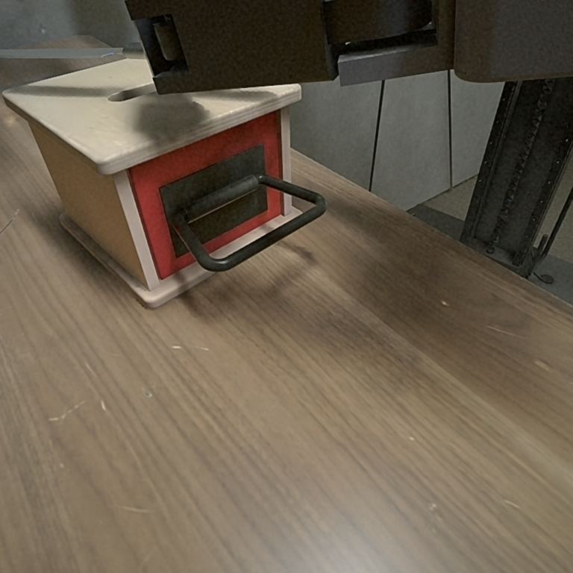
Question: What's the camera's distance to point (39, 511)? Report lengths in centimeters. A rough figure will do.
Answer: Around 21 cm.

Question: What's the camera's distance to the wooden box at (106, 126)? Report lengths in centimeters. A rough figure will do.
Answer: Around 26 cm.

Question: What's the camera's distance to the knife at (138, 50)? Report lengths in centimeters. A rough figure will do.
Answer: Around 27 cm.

